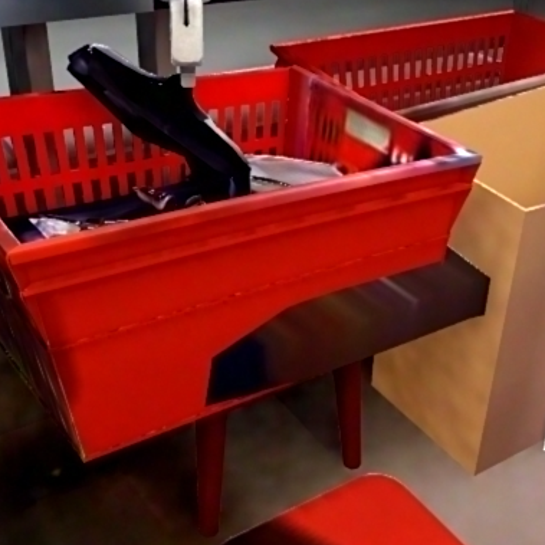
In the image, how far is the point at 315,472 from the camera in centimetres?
133.0

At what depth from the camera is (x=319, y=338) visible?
1028mm

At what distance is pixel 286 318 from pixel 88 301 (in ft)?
0.869

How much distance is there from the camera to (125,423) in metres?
0.948

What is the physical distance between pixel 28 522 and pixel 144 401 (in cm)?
42.9

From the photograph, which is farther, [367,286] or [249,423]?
[249,423]

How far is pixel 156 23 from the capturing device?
4.480 feet

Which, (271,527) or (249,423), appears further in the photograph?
(249,423)

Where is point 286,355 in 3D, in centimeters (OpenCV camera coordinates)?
(1.9, 10.6, 101.8)

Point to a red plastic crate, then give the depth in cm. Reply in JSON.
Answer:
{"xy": [168, 284], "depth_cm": 88.5}

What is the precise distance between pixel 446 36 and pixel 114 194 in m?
1.027

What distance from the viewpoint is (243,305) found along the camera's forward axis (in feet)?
3.137

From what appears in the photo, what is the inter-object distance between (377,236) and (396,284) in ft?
0.294

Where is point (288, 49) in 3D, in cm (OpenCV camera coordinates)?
(3.2, -44.4, 155.3)

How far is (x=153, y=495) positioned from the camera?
1.285m

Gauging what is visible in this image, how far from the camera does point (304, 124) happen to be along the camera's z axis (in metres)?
1.337

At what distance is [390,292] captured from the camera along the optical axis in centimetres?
106.9

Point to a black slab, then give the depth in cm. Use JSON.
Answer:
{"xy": [212, 151], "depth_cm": 99.8}
